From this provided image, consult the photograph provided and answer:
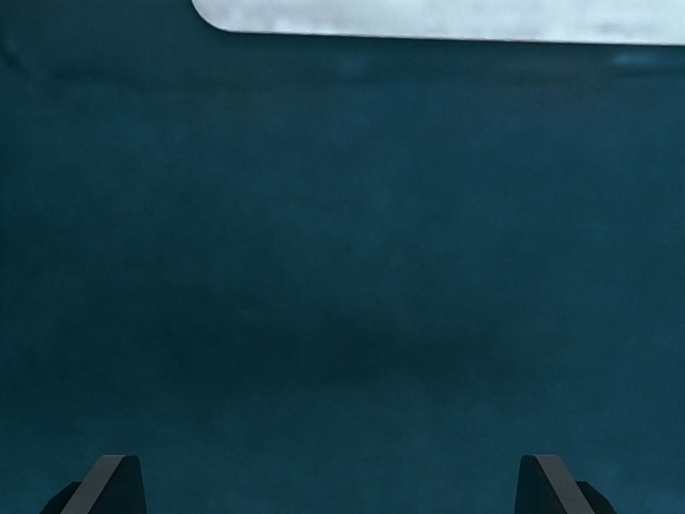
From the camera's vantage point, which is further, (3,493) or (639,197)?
(3,493)

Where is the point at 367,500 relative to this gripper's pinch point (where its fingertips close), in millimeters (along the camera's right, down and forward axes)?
(12, 38, 62)

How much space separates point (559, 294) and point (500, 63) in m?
0.07

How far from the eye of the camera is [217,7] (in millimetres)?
129

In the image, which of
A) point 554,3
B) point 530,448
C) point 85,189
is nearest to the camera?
point 554,3

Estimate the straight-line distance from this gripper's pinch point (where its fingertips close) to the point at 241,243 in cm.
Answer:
7.1

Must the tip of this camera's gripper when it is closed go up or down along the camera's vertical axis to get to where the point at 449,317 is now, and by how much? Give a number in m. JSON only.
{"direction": "up", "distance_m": 0.031}

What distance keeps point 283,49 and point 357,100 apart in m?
0.02

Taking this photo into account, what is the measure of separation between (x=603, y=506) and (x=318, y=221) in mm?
99

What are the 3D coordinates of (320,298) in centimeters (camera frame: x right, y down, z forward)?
(-0.7, 1.3, 15.6)

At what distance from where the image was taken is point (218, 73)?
0.450 ft

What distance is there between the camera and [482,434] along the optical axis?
17.0cm

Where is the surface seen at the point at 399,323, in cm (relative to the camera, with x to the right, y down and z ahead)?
(1.8, 2.1, 15.8)

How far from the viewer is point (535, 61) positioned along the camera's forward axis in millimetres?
134

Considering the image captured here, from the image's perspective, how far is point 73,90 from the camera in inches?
5.50

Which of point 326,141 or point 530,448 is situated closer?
point 326,141

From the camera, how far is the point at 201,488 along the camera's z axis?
18.0cm

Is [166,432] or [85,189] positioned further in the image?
[166,432]

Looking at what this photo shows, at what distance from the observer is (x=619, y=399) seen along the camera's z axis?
164 millimetres

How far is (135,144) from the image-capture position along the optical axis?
0.14 m

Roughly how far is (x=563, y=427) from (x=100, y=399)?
6.30 inches

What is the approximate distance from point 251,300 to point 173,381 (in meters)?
0.04

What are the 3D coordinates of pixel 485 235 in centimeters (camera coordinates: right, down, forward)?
(4.3, -0.7, 14.8)

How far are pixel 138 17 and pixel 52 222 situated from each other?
6.7cm

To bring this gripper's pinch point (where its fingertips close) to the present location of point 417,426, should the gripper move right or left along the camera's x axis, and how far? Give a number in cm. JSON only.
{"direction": "right", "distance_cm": 2.9}

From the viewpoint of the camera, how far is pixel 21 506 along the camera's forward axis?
18.6 cm

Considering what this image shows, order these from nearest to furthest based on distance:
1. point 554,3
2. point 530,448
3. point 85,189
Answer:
point 554,3 → point 85,189 → point 530,448
